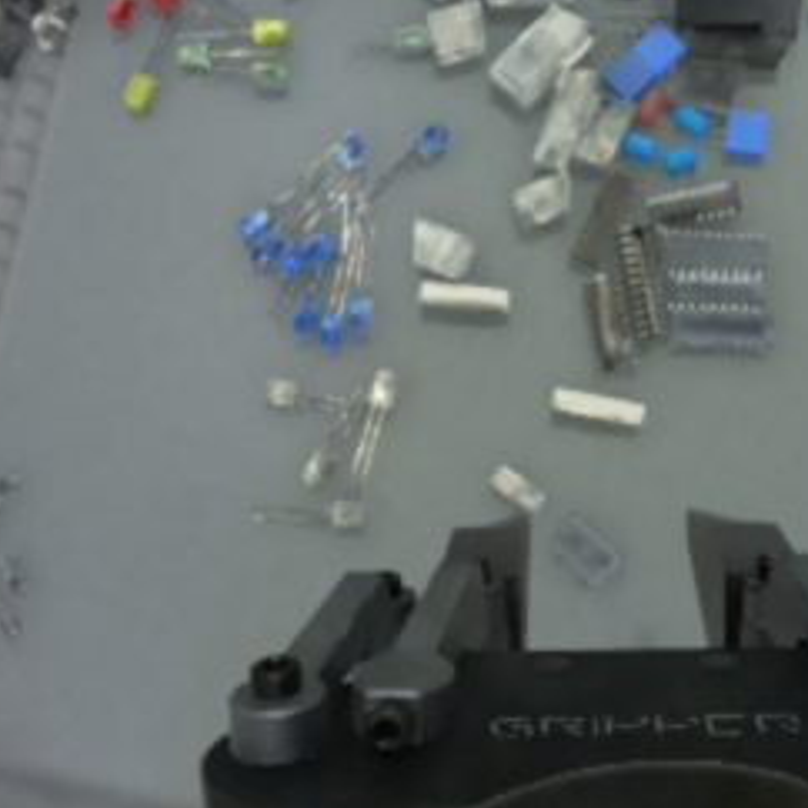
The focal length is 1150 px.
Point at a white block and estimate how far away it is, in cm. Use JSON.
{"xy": [572, 398], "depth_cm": 27.5}
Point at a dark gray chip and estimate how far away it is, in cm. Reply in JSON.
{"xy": [716, 295], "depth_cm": 27.8}
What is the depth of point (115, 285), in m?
0.294
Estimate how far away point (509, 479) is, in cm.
27.8
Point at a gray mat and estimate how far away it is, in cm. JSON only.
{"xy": [145, 435], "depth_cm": 29.0}
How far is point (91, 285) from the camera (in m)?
0.295
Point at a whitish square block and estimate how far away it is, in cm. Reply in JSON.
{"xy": [462, 35], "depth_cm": 28.5}
